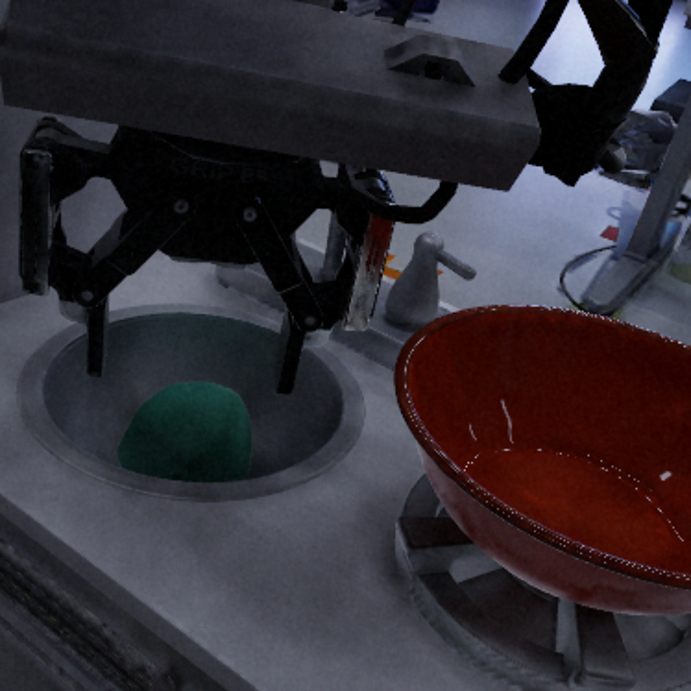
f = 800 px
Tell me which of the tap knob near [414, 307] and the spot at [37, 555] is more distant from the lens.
Of the two, the tap knob near [414, 307] and the spot at [37, 555], the farther is the tap knob near [414, 307].

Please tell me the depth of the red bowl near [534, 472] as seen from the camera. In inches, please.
The range from the camera to the red bowl near [534, 472] is 13.0 inches.

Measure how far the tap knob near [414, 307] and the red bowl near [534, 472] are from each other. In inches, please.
The straight-line distance between the tap knob near [414, 307] and the red bowl near [534, 472] is 5.1 inches.

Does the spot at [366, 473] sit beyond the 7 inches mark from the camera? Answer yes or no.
yes

